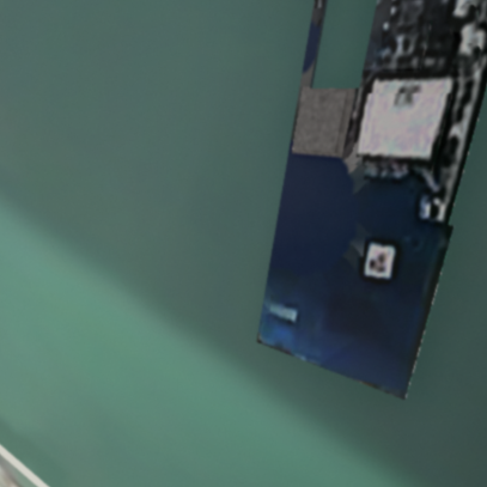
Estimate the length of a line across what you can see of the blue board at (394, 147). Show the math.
Physical size ≈ 3.6 cm
Edges: (294, 119), (464, 167)
Size in pixels = √((464 − 294)² + (167 − 119)²) = 177 px
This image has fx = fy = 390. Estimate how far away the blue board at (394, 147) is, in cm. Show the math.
Distance from the camera = focal length × physical size / size in pixels = 390 × 3.6 / 177 = 7.9 cm
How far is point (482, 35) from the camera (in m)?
0.066
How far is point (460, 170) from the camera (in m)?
0.071
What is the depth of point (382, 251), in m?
0.080
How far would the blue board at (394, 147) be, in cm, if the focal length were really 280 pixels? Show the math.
Distance from the camera = focal length × physical size / size in pixels = 280 × 3.6 / 177 = 5.7 cm
